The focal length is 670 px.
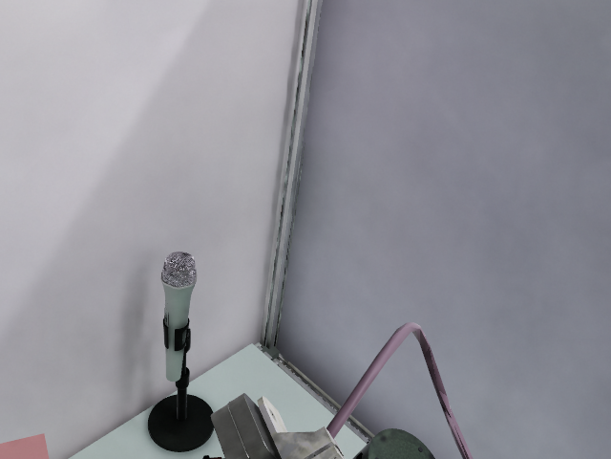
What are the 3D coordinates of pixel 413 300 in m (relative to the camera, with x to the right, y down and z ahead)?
(0.170, 0.112, 1.058)

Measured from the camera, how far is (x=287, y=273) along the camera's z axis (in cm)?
126.9

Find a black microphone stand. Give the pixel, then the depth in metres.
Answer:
(186, 424), 1.169 metres

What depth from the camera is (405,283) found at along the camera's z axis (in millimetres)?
1057

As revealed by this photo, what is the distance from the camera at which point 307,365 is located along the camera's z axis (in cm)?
134.1

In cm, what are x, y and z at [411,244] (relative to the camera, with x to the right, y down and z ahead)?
(16.1, 2.2, 101.5)

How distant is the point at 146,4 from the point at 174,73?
10.5cm

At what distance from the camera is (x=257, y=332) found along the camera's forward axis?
1.389 m

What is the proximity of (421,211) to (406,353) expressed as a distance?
271 mm

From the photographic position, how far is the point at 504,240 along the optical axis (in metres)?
0.894

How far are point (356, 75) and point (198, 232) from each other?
13.94 inches

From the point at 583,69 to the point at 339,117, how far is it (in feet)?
1.246

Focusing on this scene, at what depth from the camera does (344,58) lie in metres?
0.970

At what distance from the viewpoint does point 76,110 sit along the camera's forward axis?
2.601ft

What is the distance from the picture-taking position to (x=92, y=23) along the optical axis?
0.749 m

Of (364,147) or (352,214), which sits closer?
(364,147)

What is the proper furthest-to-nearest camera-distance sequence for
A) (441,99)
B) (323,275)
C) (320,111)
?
1. (323,275)
2. (320,111)
3. (441,99)

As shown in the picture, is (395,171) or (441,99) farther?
(395,171)
